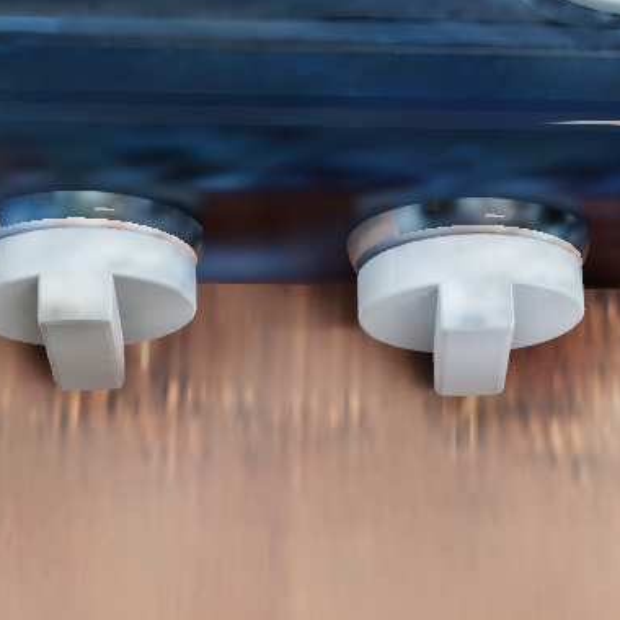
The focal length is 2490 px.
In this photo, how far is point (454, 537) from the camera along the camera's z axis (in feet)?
1.039

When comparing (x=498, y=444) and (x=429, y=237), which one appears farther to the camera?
(x=498, y=444)

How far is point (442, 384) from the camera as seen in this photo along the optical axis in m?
0.314

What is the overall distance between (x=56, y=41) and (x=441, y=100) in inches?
1.78

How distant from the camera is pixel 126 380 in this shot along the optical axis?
0.321 meters

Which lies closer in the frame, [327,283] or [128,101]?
[128,101]

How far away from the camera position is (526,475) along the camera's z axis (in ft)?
1.049

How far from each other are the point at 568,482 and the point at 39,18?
3.55 inches

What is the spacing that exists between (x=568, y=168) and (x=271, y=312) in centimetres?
5.1

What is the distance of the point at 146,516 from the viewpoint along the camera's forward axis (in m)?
0.315

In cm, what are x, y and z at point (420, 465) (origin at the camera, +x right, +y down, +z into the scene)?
(1.4, 2.0, 31.9)

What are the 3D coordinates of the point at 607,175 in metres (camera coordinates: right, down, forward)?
(0.035, -0.016, 0.294)

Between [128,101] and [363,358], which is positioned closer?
[128,101]

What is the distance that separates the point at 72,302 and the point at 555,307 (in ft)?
0.194

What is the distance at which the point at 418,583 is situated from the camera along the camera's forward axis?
314mm

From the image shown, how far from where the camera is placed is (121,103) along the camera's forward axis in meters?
0.287

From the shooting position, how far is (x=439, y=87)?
0.290 meters
